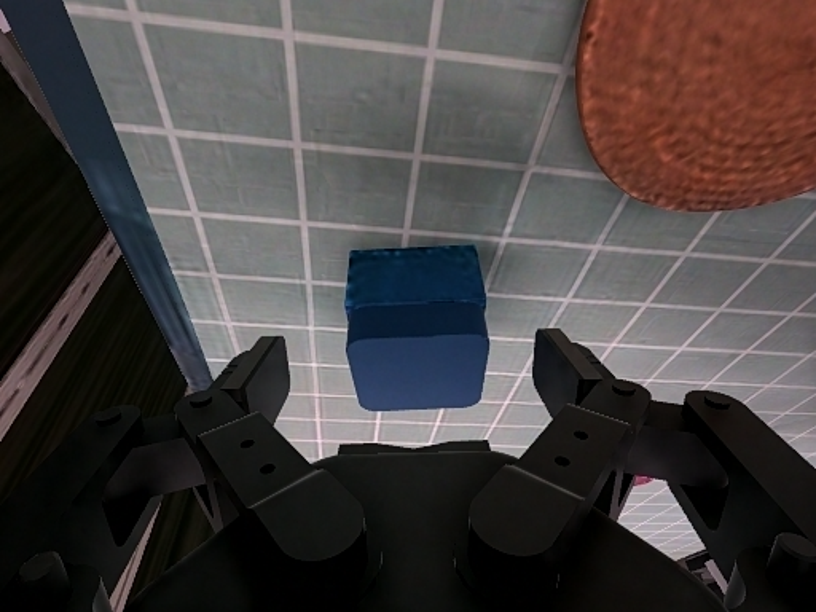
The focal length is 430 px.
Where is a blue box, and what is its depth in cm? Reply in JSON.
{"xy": [392, 294], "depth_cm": 19.1}
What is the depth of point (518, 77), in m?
0.15
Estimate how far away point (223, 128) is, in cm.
16.5
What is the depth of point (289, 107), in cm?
16.0
